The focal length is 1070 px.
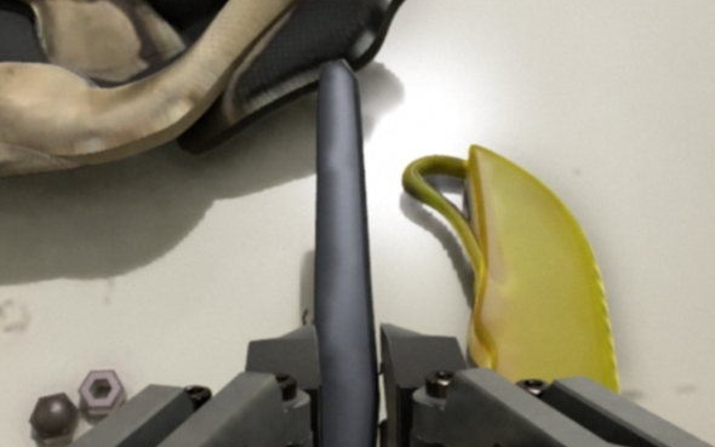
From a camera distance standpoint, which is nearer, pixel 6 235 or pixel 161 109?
pixel 161 109

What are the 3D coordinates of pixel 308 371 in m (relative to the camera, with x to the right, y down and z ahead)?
(-0.008, 0.024, 0.178)

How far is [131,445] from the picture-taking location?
13.2 cm

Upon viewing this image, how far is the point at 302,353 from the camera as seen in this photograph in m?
0.188

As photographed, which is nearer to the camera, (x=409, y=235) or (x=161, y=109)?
(x=161, y=109)

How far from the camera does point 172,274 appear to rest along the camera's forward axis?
28.3 cm

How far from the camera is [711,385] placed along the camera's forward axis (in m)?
0.274

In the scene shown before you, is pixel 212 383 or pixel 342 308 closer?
pixel 342 308

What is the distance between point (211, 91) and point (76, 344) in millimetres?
74

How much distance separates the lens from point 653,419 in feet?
0.443

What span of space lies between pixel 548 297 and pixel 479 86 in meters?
0.073

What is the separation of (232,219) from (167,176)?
23 millimetres

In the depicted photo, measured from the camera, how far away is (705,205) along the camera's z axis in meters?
0.297

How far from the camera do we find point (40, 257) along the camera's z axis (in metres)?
0.284

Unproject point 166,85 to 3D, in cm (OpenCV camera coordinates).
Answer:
(-4.7, -3.4, 26.2)

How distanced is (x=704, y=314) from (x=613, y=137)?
0.055 m

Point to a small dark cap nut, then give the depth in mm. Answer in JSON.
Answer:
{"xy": [50, 424], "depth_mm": 256}

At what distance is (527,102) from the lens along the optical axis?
310mm
